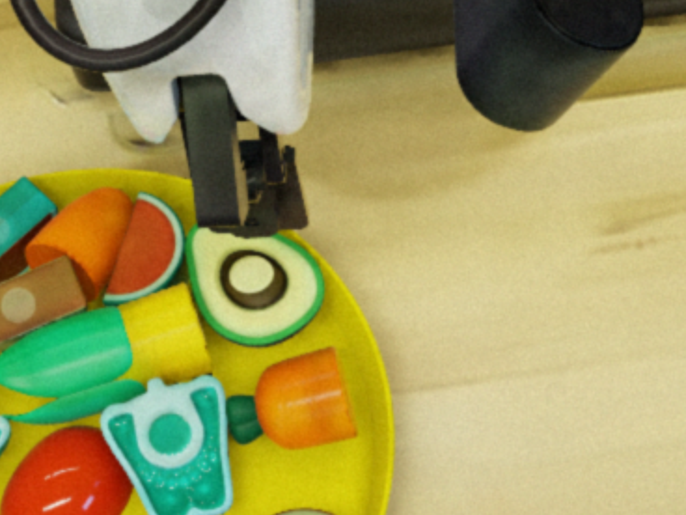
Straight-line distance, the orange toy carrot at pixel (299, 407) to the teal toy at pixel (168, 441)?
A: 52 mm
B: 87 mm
A
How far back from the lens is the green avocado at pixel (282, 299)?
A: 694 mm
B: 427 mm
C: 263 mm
A
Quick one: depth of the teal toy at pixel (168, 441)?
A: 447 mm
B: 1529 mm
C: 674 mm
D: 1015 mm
C
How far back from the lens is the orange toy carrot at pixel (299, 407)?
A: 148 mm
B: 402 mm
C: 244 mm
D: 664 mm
D
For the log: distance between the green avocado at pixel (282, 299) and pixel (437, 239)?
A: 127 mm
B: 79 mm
B
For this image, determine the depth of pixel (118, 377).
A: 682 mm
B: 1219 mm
A
